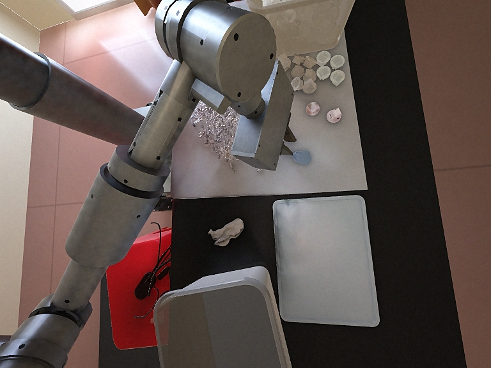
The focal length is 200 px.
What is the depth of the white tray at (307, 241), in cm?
40.3
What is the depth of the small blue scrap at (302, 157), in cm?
42.1
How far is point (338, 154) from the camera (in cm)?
42.8
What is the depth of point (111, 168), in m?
0.171
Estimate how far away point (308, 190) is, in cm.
43.4
